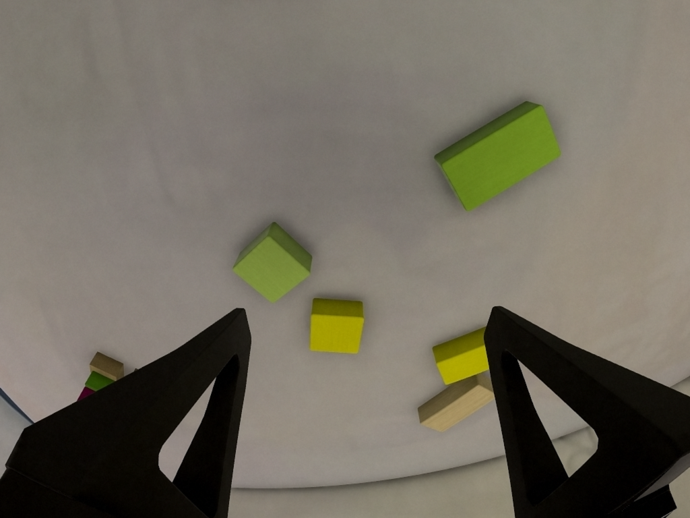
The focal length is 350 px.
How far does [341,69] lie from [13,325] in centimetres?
34.4

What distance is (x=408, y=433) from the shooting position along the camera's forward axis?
0.27m

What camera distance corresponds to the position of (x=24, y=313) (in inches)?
8.07

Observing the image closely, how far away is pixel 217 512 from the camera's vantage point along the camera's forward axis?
70 millimetres

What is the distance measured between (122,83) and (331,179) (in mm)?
114

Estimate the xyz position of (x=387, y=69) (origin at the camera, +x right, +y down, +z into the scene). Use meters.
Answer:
(0.018, -0.080, 0.131)

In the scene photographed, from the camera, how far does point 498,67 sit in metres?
0.13

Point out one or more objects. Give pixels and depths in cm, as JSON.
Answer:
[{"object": "small light green block", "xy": [275, 270], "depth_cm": 16.4}, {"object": "small yellow block", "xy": [340, 317], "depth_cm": 18.1}, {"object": "long light green block", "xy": [475, 168], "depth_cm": 13.9}]

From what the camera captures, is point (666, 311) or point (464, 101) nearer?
point (464, 101)

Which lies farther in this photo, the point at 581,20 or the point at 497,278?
the point at 497,278

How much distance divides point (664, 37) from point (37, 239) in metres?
0.41

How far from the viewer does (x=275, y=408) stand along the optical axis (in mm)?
250

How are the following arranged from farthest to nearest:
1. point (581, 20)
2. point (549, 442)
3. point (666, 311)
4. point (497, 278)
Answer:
point (666, 311)
point (497, 278)
point (581, 20)
point (549, 442)

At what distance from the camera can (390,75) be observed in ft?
0.44

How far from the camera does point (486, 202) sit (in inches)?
6.44

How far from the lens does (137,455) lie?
0.142 feet

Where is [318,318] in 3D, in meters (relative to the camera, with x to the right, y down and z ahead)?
(-0.014, 0.031, 0.181)

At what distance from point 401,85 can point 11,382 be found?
0.51 metres
